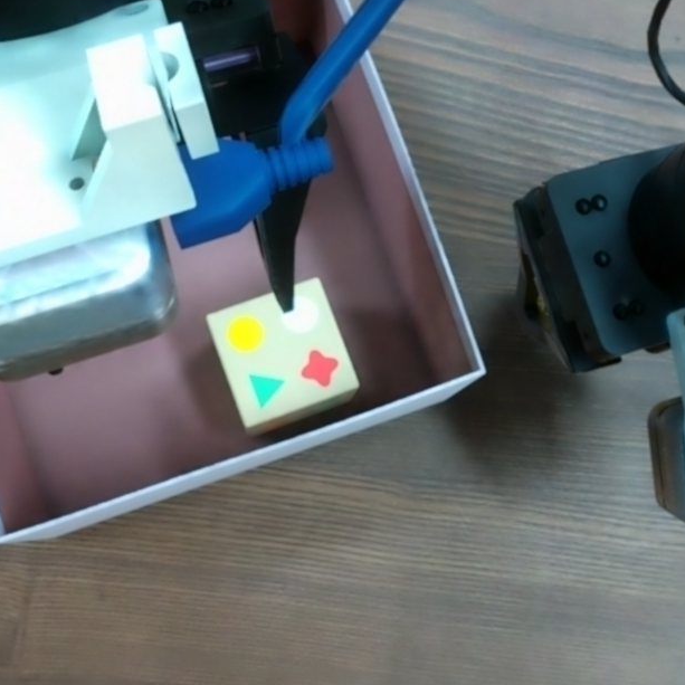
Q1. Which sits in front relative to the camera, the point at (452,146) or the point at (64,362)?
A1. the point at (64,362)

Q2. Give the depth of the cream toy cube near (278,370) relative to the camera. Use cm.
A2. 41.7 cm

Q3. If I'm looking through this camera, how far away is the point at (573,666)? Use cm.
A3. 45.5 cm

